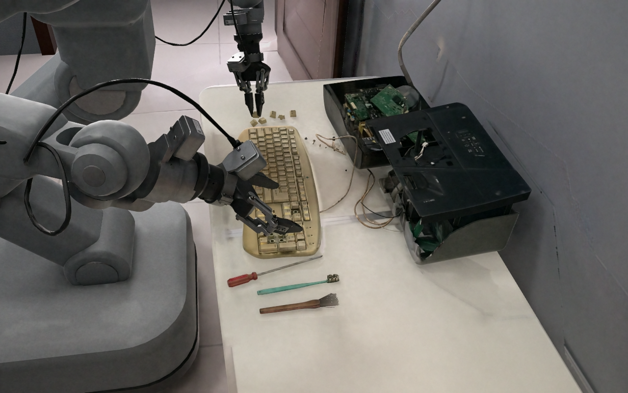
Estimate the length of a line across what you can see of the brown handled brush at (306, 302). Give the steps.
Actual size: about 14.8 cm
Endpoints: (259, 309), (337, 299)
Size in the image = sqrt((337 - 259)^2 + (309 - 299)^2) = 79 px
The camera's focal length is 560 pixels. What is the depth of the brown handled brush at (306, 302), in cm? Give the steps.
Depth = focal length * actual size / size in the image = 560 * 14.8 / 79 = 104.9 cm
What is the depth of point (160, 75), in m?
2.65
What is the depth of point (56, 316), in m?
1.31
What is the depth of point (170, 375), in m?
1.41
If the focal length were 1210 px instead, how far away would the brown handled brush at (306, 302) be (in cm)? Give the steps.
Depth = focal length * actual size / size in the image = 1210 * 14.8 / 79 = 226.7 cm
